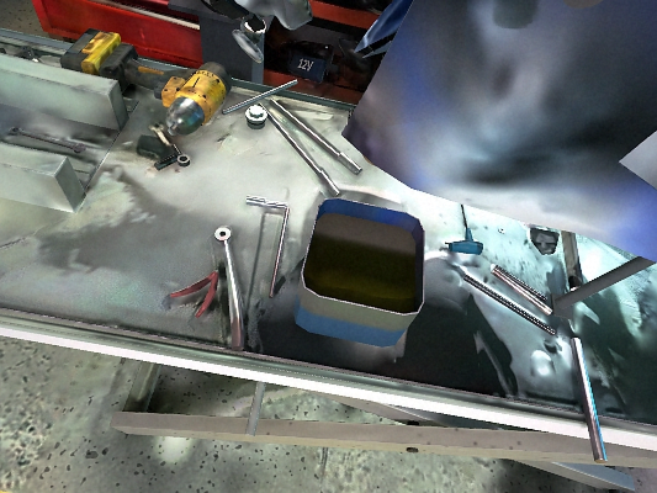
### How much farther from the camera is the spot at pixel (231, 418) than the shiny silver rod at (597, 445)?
The spot at pixel (231, 418) is farther by 48.9 cm.

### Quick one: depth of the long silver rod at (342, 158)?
Roughly 84.9 cm from the viewpoint.

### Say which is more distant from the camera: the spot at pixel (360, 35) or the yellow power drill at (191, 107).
The spot at pixel (360, 35) is the farther one.

